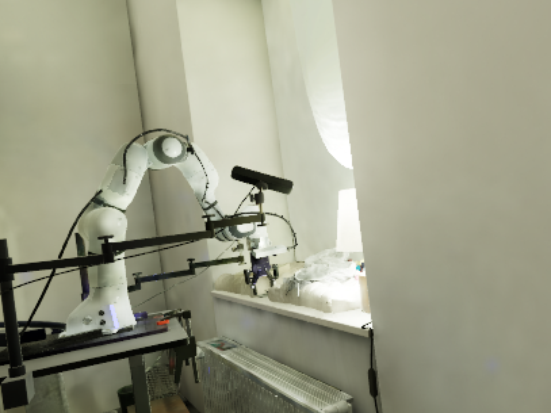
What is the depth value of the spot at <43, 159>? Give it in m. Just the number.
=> 2.95
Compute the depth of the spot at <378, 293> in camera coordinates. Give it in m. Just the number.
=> 1.13
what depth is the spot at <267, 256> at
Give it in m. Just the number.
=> 1.87
